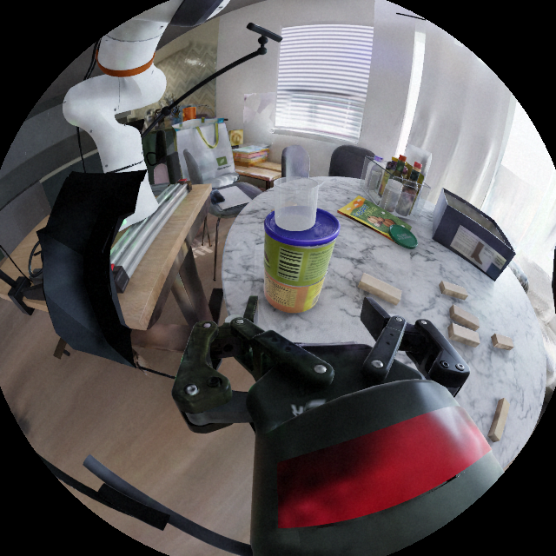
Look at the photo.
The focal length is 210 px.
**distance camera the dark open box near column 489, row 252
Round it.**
The camera is 35 cm from the dark open box near column 489, row 252.

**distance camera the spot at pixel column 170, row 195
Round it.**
The camera is 54 cm from the spot at pixel column 170, row 195.

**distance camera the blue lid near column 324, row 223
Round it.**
The camera is 22 cm from the blue lid near column 324, row 223.

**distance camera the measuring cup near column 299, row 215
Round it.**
The camera is 19 cm from the measuring cup near column 299, row 215.

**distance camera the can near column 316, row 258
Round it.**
The camera is 21 cm from the can near column 316, row 258.

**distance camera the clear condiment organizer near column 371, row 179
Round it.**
The camera is 60 cm from the clear condiment organizer near column 371, row 179.

